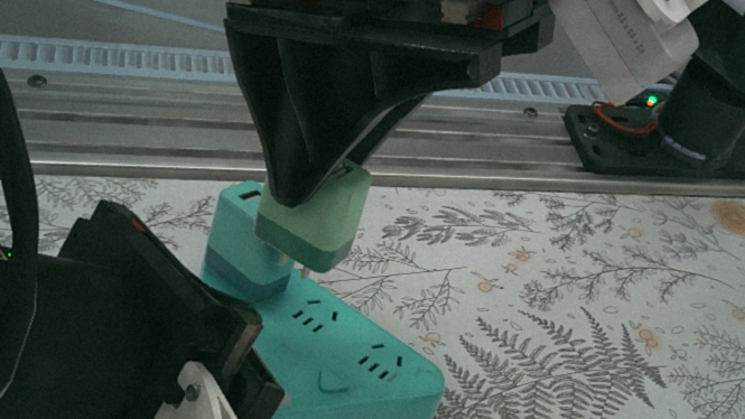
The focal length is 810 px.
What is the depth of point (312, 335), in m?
0.405
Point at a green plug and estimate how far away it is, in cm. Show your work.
Position in the image: (320, 233)
Opposite edges: (259, 200), (357, 228)
Size in the image = √((357 − 259)² + (228 − 200)²) = 102 px
Real size ≈ 4.4 cm
Distance from the camera = focal length × real size ÷ size in the image = 810 × 4.4 ÷ 102 = 34.9 cm
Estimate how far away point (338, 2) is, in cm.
30.4
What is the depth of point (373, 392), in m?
0.390
